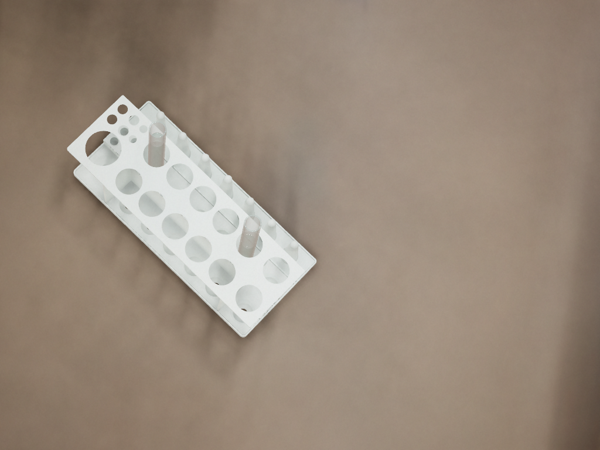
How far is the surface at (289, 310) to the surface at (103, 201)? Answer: ~0.20 m
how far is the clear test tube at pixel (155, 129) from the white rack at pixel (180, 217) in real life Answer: ~0.10 m
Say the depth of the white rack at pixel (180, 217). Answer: ~1.24 m
